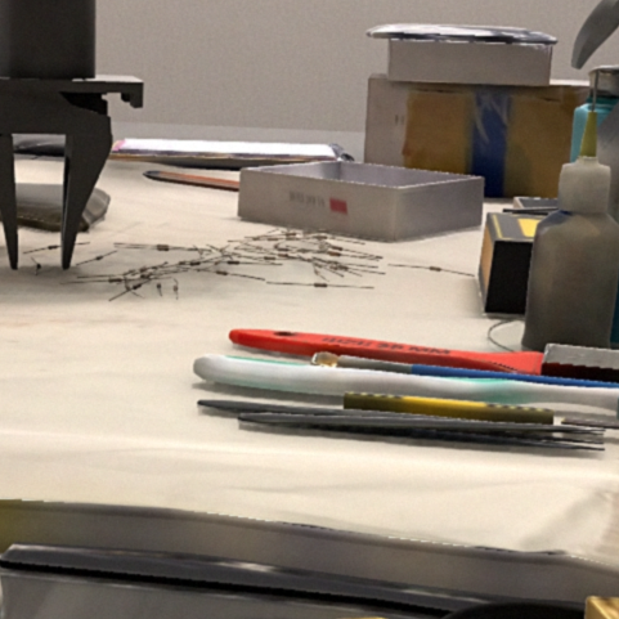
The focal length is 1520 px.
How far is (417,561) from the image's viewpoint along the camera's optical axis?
389mm

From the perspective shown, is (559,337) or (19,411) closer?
(19,411)

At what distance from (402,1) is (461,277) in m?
1.757

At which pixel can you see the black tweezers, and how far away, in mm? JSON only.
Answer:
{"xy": [404, 426], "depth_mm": 508}

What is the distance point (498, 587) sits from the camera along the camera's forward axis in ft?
1.256

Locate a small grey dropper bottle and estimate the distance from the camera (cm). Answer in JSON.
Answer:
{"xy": [568, 246], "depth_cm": 63.8}

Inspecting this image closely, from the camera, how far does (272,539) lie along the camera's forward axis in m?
0.398

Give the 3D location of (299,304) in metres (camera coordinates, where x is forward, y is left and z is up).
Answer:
(0.741, 0.005, 0.003)

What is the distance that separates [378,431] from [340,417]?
1.5 centimetres

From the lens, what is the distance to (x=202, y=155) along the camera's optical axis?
1350 millimetres

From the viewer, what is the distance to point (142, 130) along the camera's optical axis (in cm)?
177.8

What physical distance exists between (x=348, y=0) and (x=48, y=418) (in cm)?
209.4

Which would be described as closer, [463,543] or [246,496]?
[463,543]

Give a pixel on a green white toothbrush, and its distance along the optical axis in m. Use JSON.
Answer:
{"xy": [246, 373], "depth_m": 0.562}

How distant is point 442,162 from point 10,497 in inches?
32.43

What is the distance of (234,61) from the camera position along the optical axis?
2.569 metres

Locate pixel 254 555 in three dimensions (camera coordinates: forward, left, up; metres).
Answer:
(0.397, 0.015, -0.065)

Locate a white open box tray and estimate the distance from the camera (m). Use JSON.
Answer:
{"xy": [323, 191], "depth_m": 0.986}

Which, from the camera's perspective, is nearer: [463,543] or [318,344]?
[463,543]

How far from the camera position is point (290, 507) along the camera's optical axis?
16.22 inches

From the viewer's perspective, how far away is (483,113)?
1.188m
